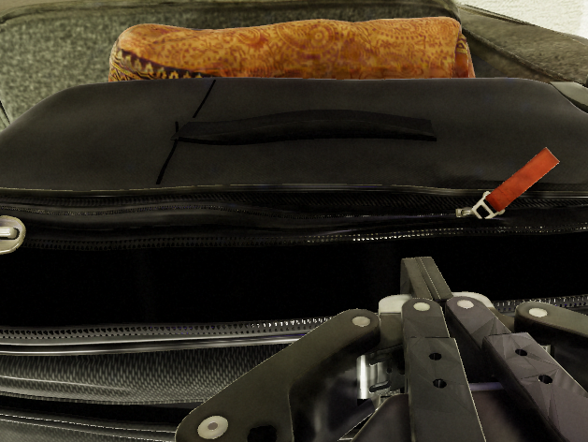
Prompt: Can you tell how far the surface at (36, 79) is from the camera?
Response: 52.7 centimeters

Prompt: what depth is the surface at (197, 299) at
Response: 43.2 centimeters

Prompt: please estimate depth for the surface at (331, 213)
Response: 22.6 centimeters

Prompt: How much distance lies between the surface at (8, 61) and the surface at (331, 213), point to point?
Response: 47.6 centimeters

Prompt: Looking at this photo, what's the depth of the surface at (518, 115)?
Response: 29.9 centimeters

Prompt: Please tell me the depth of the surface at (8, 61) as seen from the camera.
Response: 51.9 centimeters

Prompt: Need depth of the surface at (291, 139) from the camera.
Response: 28.1 centimeters

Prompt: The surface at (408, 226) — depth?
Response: 20.4 centimeters

